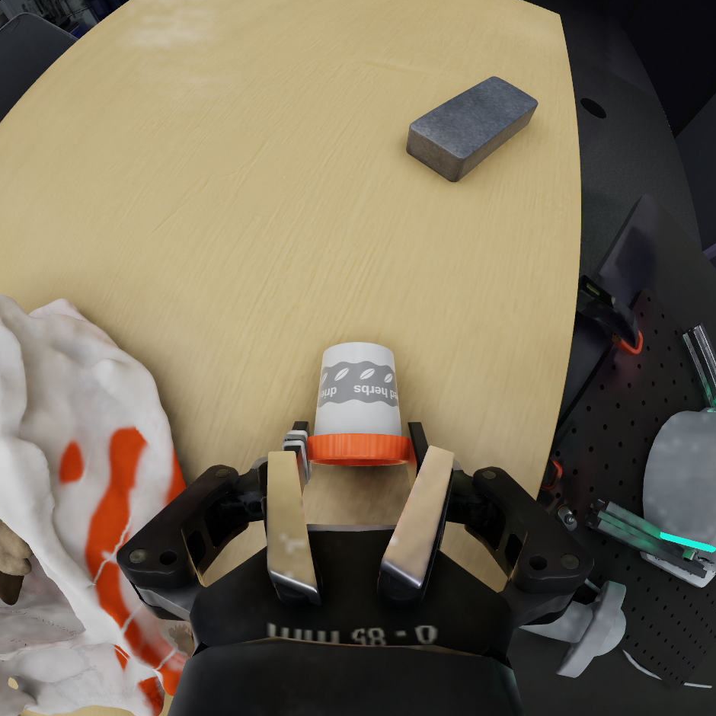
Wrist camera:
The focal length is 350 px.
Can you tell how far the dark grey rectangular block located at 448,135 is from the camera? Round it. Use a full sentence. The camera is separated from the dark grey rectangular block located at 448,135 by 0.21 m.
How far is the point at 88,148 to the point at 186,287? Round it. Use a full sentence. Measured point to point, the point at 88,148 and the point at 186,287 are 0.25 m apart.
Is the point at 186,287 less than 0.1 m from the camera? No
Does the point at 460,167 fall at a range of less than 0.1 m from the camera? No
Give me the range from the camera to the point at 372,342. Round it. Use a full sentence. By my estimate, the point at 372,342 is 0.21 m from the camera.
Which one is deeper in the image, the point at 110,244 or the point at 591,262? Use a full sentence. Of the point at 591,262 and the point at 110,244, the one sitting further away is the point at 591,262.
how far between the point at 372,342 and the dark grey rectangular block located at 448,135
Round it. Use a full sentence. The distance separating the point at 372,342 and the dark grey rectangular block located at 448,135 is roughly 0.16 m.
